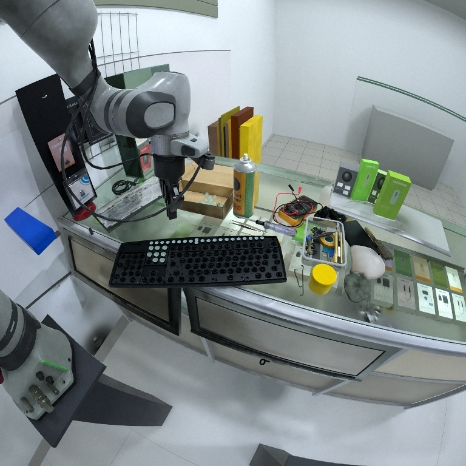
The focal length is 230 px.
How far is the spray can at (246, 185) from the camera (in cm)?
64.8
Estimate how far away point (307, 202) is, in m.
0.69
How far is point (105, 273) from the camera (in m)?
0.70
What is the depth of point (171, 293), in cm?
58.7
